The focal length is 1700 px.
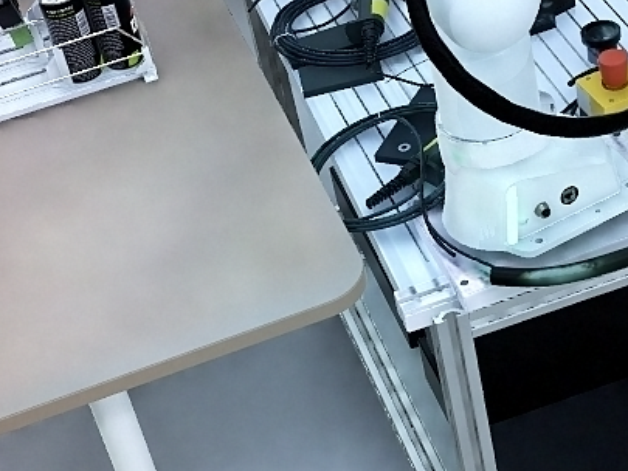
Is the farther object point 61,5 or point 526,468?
point 526,468

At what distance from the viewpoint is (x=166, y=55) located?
212.1 cm

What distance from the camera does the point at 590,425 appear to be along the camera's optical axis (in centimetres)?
241.9

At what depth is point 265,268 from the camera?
1760 millimetres

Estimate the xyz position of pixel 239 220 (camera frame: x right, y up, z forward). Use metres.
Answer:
(-0.080, 0.016, 1.832)

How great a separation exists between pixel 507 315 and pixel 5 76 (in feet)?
2.299

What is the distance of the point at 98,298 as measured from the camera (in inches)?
69.90

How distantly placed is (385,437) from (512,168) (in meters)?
1.041

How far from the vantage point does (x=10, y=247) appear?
187.4 centimetres

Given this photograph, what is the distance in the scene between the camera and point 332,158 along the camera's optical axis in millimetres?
2181

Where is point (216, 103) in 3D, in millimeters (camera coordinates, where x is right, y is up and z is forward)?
(-115, 157, 2017)

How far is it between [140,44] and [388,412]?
0.836 meters

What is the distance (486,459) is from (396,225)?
1.009ft

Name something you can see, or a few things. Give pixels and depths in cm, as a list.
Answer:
- tied cable coil [340, 59]: 229.3 cm
- enabling switch [402, 178]: 206.3 cm
- black soda can [100, 0]: 202.4 cm

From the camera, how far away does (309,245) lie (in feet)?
5.827

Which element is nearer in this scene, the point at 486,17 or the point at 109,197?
the point at 486,17

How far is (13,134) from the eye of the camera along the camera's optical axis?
204.9 centimetres

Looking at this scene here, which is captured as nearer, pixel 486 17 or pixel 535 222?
pixel 486 17
